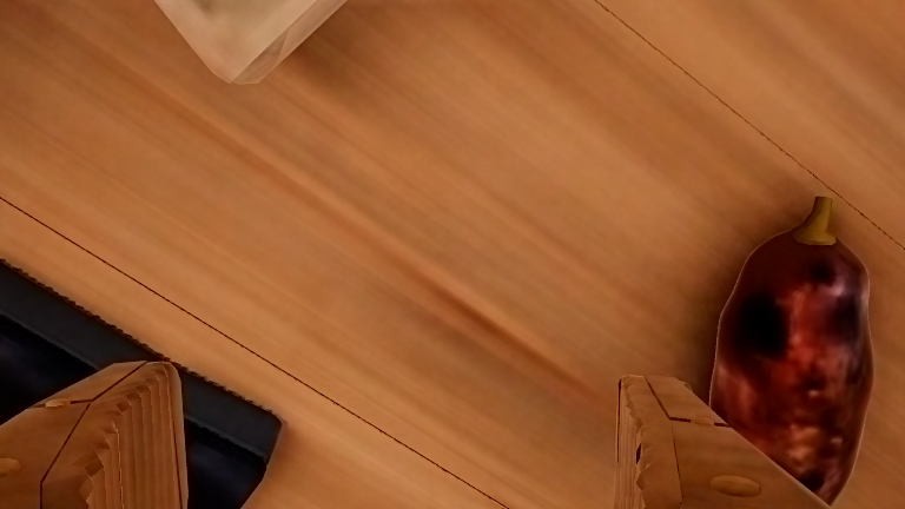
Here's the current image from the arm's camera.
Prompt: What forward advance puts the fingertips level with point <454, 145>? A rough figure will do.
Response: 11 cm

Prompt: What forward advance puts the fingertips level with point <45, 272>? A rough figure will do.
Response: 12 cm

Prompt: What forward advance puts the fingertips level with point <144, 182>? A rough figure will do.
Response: 11 cm

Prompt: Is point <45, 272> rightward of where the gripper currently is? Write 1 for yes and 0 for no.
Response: 0

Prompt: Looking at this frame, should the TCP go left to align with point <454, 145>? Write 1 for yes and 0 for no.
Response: 0

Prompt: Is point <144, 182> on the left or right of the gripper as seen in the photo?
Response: left

